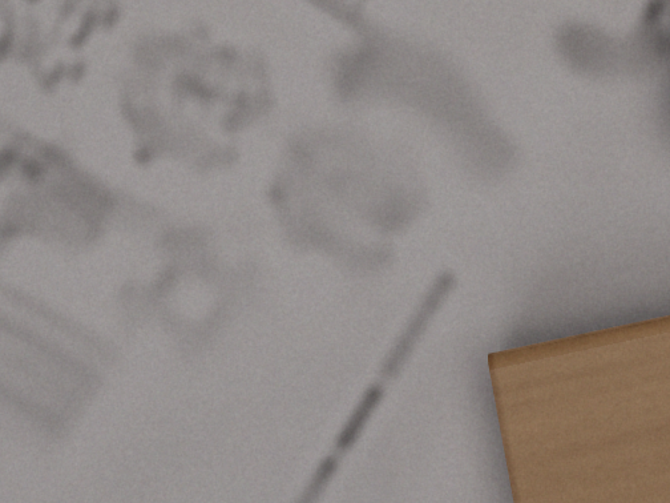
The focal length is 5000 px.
distance camera to pixel (1, 212) (centimeters) ... 66.6
distance camera to pixel (174, 132) (centimeters) ... 66.3
distance camera to pixel (585, 100) (centimeters) ... 65.2
distance camera to pixel (210, 337) (centimeters) ... 65.7
distance camera to pixel (371, 474) (centimeters) ... 65.0
distance camera to pixel (334, 338) (centimeters) ... 65.4
lens-to-pixel (414, 104) distance (centimeters) ... 65.7
